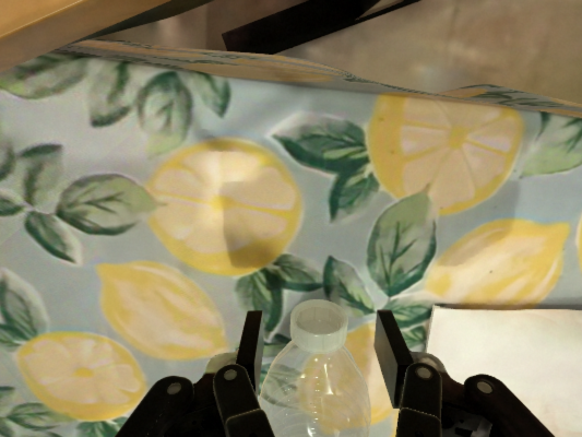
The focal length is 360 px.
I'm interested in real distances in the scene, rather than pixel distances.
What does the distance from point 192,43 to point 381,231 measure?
0.809m

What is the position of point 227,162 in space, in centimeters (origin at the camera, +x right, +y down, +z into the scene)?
(-3.1, -2.8, 17.8)

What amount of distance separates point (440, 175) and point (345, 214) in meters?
0.051

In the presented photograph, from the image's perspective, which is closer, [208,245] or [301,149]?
[301,149]

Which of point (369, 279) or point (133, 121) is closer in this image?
point (133, 121)

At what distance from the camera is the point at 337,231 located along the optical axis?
0.627 ft

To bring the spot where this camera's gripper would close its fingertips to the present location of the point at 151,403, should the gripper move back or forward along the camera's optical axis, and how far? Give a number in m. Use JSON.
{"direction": "back", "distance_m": 0.060}

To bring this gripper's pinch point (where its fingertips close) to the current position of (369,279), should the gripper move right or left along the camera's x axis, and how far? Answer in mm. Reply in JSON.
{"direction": "right", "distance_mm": 31}

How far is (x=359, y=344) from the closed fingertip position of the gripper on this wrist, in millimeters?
57

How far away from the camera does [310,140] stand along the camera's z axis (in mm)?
173

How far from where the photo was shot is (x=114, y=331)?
218mm

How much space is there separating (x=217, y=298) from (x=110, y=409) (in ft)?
0.385

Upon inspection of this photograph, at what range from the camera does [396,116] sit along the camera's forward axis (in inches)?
6.64

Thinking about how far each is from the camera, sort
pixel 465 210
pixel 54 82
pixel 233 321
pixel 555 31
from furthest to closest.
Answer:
pixel 555 31 → pixel 233 321 → pixel 465 210 → pixel 54 82

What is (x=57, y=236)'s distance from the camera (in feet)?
0.641

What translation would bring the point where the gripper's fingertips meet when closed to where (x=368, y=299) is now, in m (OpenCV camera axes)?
(0.031, -0.004, 0.030)

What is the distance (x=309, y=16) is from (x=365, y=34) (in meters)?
0.155

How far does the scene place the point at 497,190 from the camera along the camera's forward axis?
0.182m

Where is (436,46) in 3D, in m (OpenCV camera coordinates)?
(0.336, -0.397, 0.827)

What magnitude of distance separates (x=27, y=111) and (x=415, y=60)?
2.785ft

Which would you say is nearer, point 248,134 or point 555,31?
point 248,134

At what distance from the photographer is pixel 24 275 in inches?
8.06

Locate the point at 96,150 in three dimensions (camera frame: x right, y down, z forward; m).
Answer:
(-0.094, -0.033, 0.177)

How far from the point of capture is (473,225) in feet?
0.620

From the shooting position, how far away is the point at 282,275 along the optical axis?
0.202 meters

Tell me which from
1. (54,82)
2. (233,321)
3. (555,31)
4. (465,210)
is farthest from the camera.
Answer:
(555,31)

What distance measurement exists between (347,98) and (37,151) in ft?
0.498
